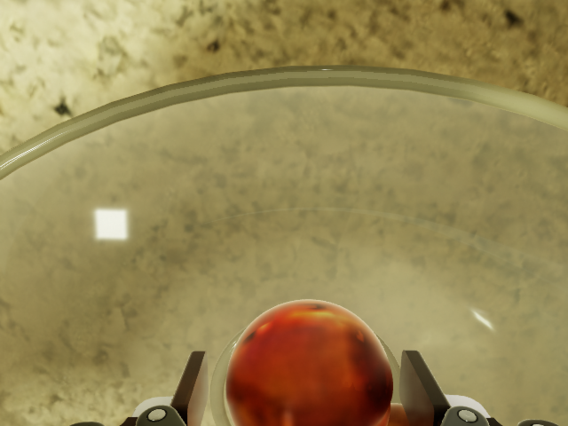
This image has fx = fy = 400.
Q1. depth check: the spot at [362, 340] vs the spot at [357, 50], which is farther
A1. the spot at [357, 50]

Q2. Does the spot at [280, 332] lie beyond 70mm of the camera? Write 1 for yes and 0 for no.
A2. 1

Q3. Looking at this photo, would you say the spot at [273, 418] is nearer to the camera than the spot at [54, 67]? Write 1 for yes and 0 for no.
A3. 1

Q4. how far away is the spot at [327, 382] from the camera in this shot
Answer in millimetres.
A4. approximately 129mm

